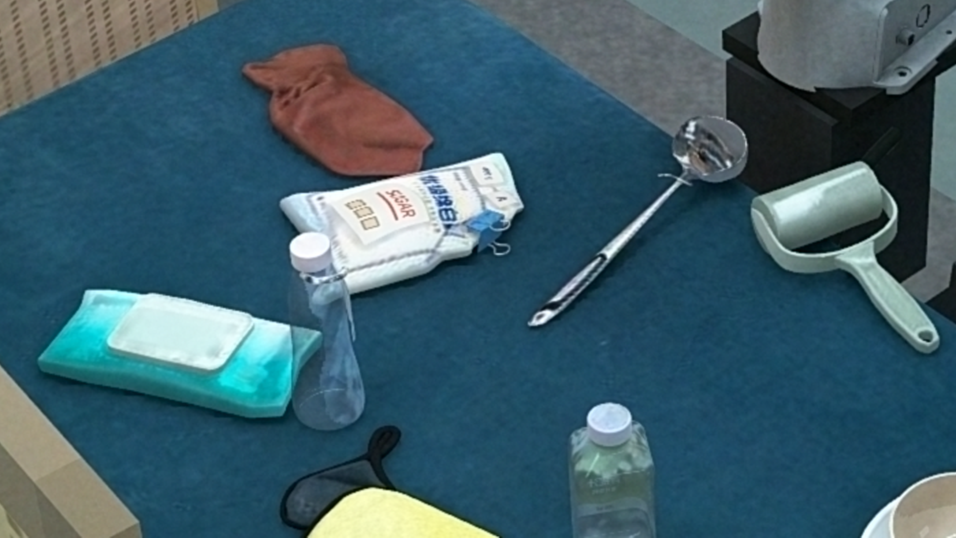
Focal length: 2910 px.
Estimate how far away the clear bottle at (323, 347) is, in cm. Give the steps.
True span ≈ 4.7 cm
Opposite edges: (292, 351), (351, 344)
Span in pixels = √((351 - 292)² + (351 - 344)²) = 59 px
Distance from the camera = focal length × true span / span in pixels = 2910 × 4.7 / 59 = 231.8 cm
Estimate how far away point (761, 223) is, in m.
2.512
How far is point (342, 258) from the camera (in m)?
2.504
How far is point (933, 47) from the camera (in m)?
2.719
